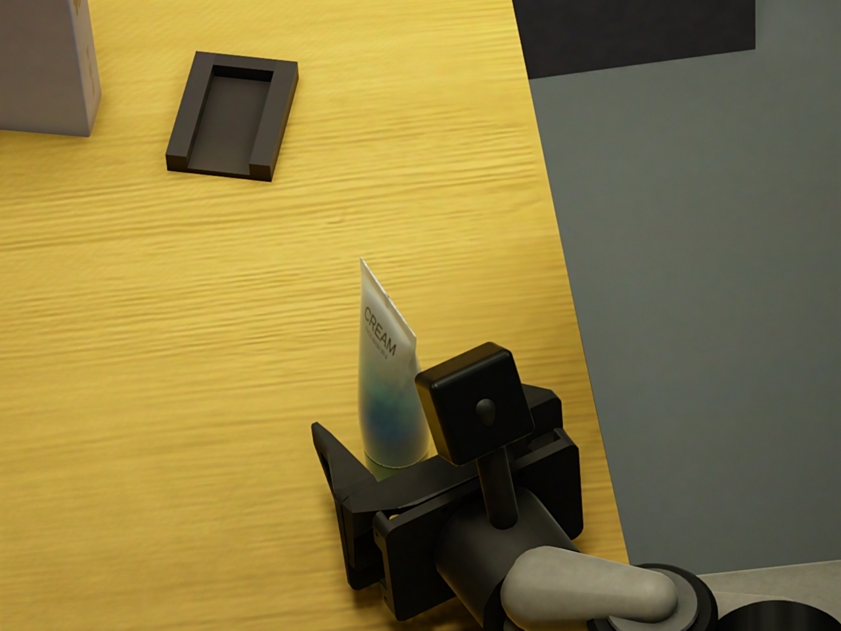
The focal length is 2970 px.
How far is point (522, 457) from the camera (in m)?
1.361
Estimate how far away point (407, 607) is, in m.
1.377
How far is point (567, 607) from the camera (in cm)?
130.4
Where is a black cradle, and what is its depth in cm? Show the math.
Position in the image: (242, 128)
Edge pixels: (180, 102), (285, 130)
Apparent span = sqrt((285 - 180)^2 + (130 - 102)^2) = 109 px
Real span ≈ 5.9 cm
Distance from the camera = focal length * real span / apparent span = 2970 * 5.9 / 109 = 160.8 cm
